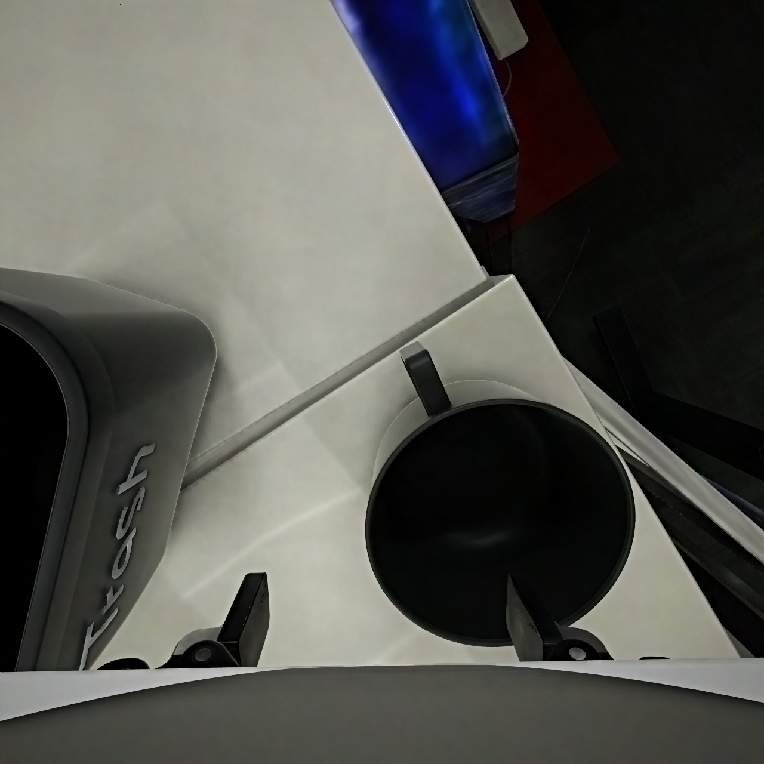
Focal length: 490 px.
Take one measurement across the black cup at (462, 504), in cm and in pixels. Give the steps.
True span ≈ 13.3 cm
Opposite edges: (374, 463), (617, 578)
Apparent span = sqrt((617 - 374)^2 + (578 - 463)^2) = 269 px
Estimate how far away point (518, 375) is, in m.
0.306
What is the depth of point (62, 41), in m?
0.269
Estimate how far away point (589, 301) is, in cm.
133.8
